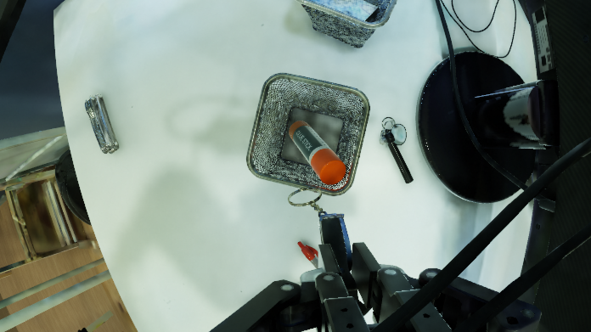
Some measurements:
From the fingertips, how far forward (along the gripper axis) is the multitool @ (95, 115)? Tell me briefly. 235 mm from the fingertips.
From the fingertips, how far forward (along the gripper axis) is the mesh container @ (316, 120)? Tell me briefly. 213 mm from the fingertips.
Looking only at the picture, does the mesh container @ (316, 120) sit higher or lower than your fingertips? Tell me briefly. In the picture, the mesh container @ (316, 120) appears higher than the fingertips.
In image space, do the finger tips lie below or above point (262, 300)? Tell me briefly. The finger tips appear above point (262, 300) in the picture.
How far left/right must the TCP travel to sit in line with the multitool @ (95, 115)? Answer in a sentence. That's 313 mm to the left.
